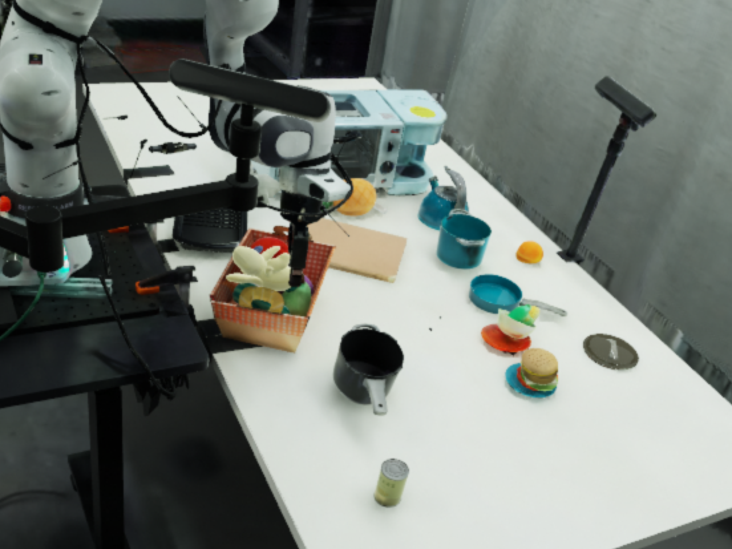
[request] Give me the depth of the teal frying pan at (x=482, y=287). A rough figure will do. Answer in a sentence.
[reply] The teal frying pan at (x=482, y=287) is at a depth of 185 cm.
[request] Is the camera closer to the surface at (x=306, y=509) than to the black saucepan at (x=367, y=355)?
[reply] yes
[request] What's the distance from my viewpoint to the small can at (x=396, y=471)? A rough figure will do. Answer in a sentence.
[reply] The camera's distance to the small can at (x=396, y=471) comes out to 127 cm.
